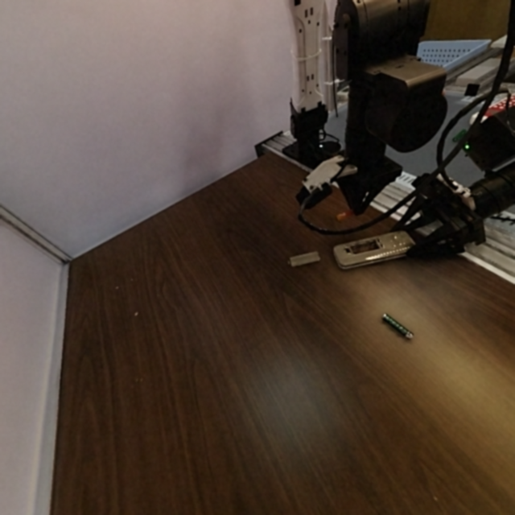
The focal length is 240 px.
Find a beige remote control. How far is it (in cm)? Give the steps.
Position in the image: (351, 253)
Edge pixels: (335, 258), (413, 240)
Size in pixels = sqrt((413 - 335)^2 + (258 - 240)^2) = 80 px
Real size ≈ 13.3 cm
Depth = focal length * real size / size in pixels = 240 * 13.3 / 80 = 39.9 cm
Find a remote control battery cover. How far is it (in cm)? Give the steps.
Position in the image: (294, 261)
Edge pixels: (291, 262), (318, 256)
Size in pixels = sqrt((318 - 291)^2 + (262 - 256)^2) = 28 px
Real size ≈ 5.4 cm
Depth = focal length * real size / size in pixels = 240 * 5.4 / 28 = 46.3 cm
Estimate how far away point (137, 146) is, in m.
0.657
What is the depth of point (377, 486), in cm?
25.1
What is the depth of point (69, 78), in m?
0.522
